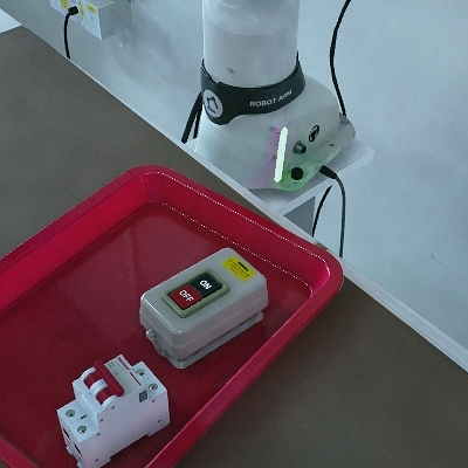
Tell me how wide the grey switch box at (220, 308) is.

approximately 7 cm

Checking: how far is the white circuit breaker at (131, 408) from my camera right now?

approximately 60 cm

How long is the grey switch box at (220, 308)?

approximately 11 cm

